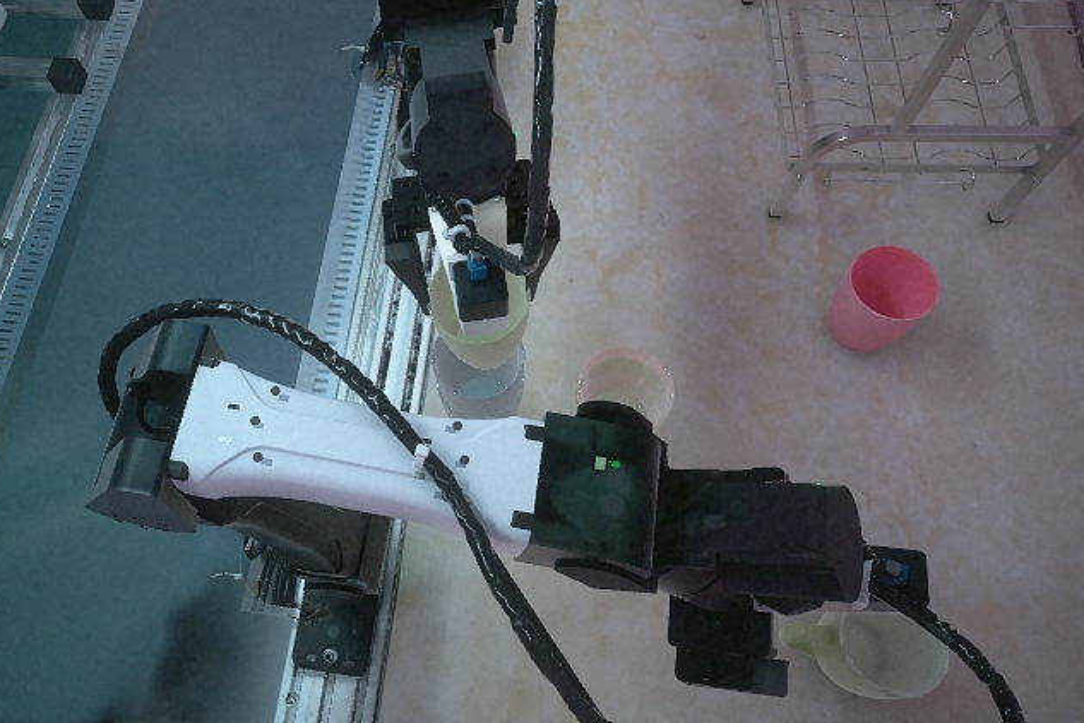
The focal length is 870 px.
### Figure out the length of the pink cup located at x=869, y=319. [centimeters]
It's 11.3 cm long.

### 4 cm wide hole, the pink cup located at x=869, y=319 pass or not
No

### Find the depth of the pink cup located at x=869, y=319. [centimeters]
The pink cup located at x=869, y=319 sits about 80.7 cm away.

